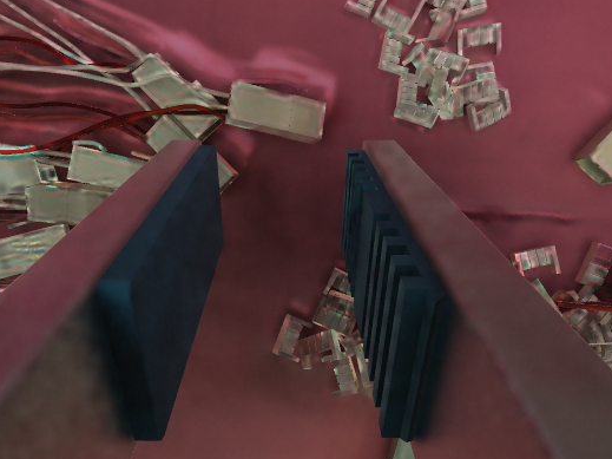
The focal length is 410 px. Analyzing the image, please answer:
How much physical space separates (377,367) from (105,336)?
3.0 centimetres

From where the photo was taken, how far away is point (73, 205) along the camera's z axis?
0.11m

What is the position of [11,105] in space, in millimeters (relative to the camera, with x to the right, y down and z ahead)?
(-84, -35, 112)

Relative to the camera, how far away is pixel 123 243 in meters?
0.04

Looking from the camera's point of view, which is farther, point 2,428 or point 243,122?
point 243,122

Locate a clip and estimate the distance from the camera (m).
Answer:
[527, 256], 0.123 m

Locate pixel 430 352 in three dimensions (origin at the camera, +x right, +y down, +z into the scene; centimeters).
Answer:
(1.2, 1.1, 3.9)

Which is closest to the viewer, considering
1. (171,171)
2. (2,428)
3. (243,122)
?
(2,428)

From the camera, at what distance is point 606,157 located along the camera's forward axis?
0.393ft

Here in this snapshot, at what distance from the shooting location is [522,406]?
2.5 cm

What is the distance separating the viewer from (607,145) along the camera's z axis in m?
0.12

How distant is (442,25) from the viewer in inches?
4.62

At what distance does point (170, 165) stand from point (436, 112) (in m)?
0.08

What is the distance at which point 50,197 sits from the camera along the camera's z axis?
0.11 m

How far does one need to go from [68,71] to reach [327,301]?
0.09 meters

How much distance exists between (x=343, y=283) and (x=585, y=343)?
9.1 cm

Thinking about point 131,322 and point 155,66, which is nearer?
point 131,322

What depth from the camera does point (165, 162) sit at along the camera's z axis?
0.210ft
